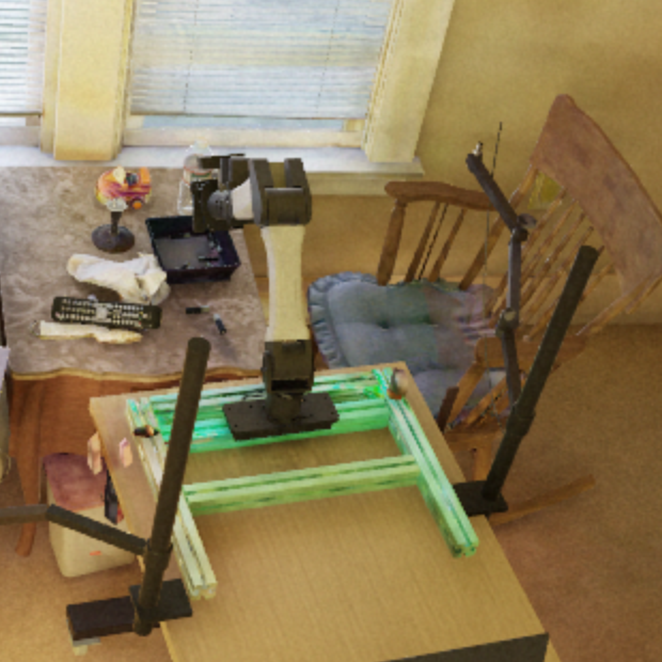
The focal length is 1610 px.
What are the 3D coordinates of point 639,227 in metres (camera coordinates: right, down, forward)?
(0.618, -0.207, 3.266)

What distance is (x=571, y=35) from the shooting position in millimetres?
3708

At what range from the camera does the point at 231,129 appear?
12.329 feet

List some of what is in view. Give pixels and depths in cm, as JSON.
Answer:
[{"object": "black box", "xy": [225, 268], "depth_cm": 331.8}, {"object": "rocking chair", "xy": [564, 144], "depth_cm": 345.2}, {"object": "orange toy vehicle", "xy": [142, 188], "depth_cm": 346.9}, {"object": "black remote control", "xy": [133, 319], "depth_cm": 316.8}, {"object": "white cloth", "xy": [95, 270], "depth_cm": 323.9}]

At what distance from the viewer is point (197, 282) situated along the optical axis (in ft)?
10.972

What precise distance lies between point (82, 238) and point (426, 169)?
938 millimetres

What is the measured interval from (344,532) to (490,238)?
1088 mm

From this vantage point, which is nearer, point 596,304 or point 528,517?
point 528,517

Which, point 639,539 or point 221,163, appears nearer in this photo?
point 221,163

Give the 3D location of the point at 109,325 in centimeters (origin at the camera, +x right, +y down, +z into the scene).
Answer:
(-43.8, -1.1, 317.6)

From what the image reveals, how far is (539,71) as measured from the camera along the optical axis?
3764 mm

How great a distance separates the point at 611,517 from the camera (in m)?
3.870

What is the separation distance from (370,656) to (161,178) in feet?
4.655

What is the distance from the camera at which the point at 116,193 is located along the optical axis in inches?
135.70

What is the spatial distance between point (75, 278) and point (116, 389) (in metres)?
0.278

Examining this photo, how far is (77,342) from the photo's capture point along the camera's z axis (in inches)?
124.01

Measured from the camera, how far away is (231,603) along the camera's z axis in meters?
2.560

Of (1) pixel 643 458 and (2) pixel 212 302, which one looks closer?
(2) pixel 212 302
